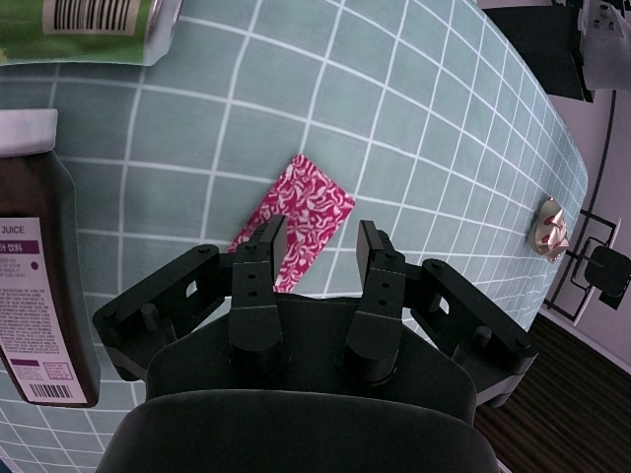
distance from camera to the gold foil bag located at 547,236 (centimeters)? 35.2cm
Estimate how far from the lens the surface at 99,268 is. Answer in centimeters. 13.3cm
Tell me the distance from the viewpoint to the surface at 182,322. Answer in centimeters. 9.6cm
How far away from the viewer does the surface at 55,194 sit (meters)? 0.084m
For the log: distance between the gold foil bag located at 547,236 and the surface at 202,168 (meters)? 0.465m
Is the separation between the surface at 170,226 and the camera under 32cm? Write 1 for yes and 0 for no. 1
